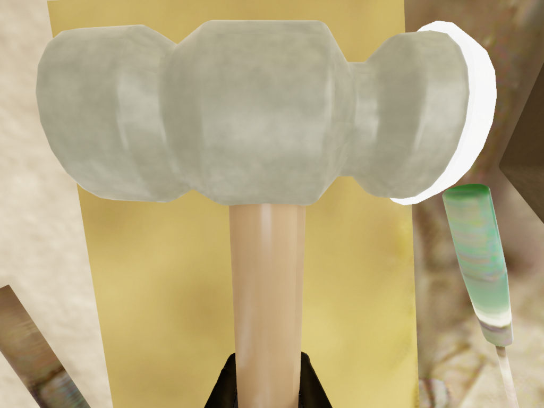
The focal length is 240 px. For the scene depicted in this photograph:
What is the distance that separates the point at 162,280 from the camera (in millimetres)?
100

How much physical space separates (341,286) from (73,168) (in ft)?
0.313

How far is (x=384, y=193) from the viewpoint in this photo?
46mm

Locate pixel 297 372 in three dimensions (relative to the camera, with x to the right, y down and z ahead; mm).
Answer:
(7, 45, 64)

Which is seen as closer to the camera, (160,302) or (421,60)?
(421,60)

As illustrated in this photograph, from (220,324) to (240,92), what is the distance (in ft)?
0.326

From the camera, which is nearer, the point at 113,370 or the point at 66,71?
the point at 66,71

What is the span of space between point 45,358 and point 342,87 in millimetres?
193

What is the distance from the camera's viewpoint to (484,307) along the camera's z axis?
120 mm

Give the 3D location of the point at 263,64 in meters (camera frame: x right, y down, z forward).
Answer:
(-0.001, -0.019, 0.033)

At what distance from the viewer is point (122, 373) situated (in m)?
0.108

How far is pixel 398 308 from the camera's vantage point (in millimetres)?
102

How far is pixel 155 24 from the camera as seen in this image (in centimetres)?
8.4

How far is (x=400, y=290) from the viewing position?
0.329ft

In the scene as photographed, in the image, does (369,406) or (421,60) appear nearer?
(421,60)

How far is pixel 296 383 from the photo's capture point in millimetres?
65

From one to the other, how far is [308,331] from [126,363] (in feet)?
0.269
